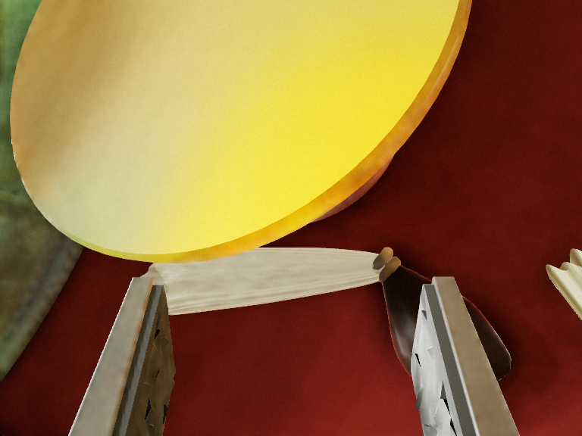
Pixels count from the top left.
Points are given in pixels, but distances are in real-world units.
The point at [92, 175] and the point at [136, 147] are 1.5 centimeters apart.
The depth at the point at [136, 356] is 11.2 centimeters.
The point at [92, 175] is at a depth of 18.3 centimeters.
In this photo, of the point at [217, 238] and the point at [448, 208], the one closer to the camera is the point at [217, 238].
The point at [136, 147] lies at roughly 18.0 centimeters from the camera.
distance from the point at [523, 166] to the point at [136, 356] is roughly 14.2 centimeters
